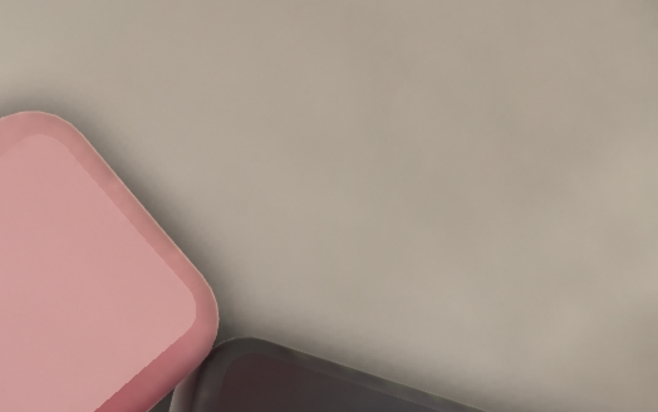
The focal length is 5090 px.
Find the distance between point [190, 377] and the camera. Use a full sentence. Measured from the camera, point [190, 377] is 606 mm away.
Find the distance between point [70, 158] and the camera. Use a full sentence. Measured from the camera, point [70, 158] is 601 mm away.
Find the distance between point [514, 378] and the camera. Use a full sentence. Measured from the camera, point [514, 378] is 631 mm away.
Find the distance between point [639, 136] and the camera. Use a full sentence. Measured from the camera, point [639, 136] is 646 mm away.
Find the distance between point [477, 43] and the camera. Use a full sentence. Measured from the camera, point [477, 43] is 642 mm away.
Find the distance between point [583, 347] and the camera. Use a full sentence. Measured from the camera, point [583, 347] is 635 mm away.
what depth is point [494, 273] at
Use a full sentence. The camera sees point [494, 273] at a depth of 634 mm.
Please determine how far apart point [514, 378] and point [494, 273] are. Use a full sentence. The Euclidean distance from point [514, 378] to point [494, 273] measures 14 mm.
